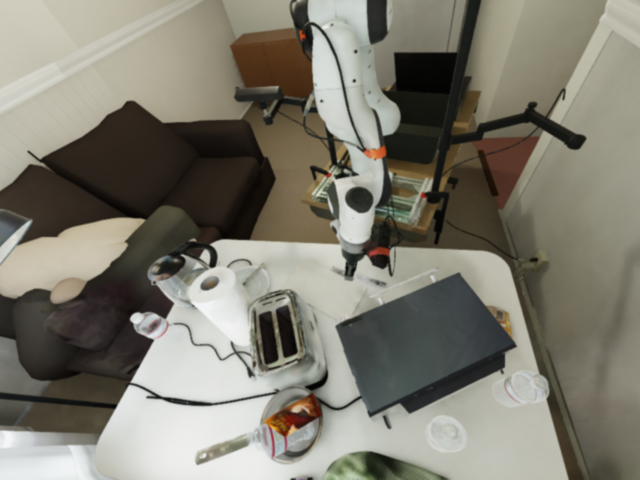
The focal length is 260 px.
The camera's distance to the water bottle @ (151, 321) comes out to 0.806 meters.
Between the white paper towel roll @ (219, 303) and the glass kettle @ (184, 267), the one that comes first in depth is the white paper towel roll.
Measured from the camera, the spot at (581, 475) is 1.010 meters away.
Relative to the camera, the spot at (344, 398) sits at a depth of 0.721 meters.
